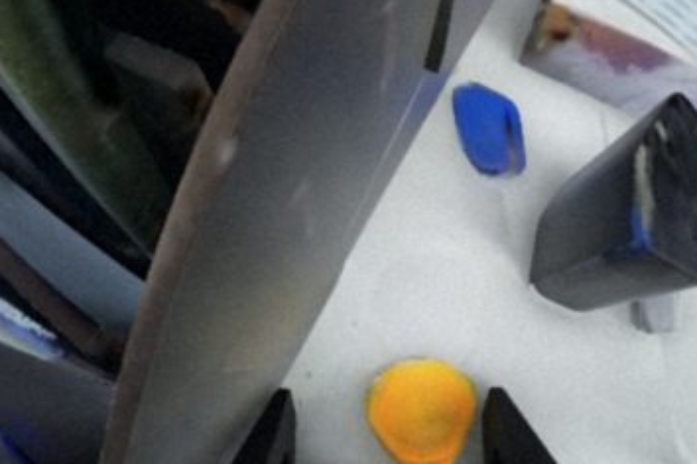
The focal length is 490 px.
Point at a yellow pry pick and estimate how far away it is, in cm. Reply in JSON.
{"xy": [422, 431], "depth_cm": 12.1}
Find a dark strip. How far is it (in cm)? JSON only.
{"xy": [443, 24], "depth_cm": 8.1}
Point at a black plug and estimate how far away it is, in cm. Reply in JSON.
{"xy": [611, 246], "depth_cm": 8.7}
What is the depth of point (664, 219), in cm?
7.8
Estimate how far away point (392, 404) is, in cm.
12.3
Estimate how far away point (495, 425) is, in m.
0.108
